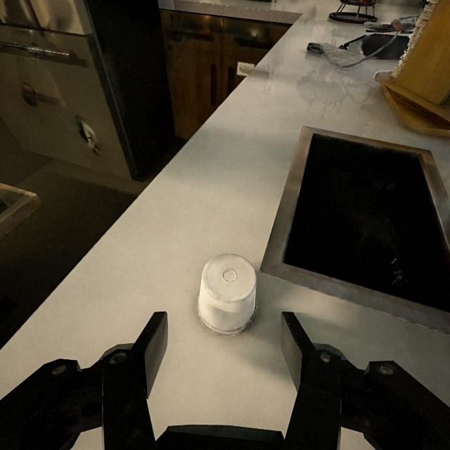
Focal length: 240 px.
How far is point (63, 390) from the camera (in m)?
0.082
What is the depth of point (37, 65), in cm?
117.1
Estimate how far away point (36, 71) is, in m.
1.200
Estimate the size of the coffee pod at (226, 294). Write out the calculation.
True size ≈ 6.2 cm
Endpoints: (226, 254), (226, 336)
Apparent size = 336 − 254 = 82 px
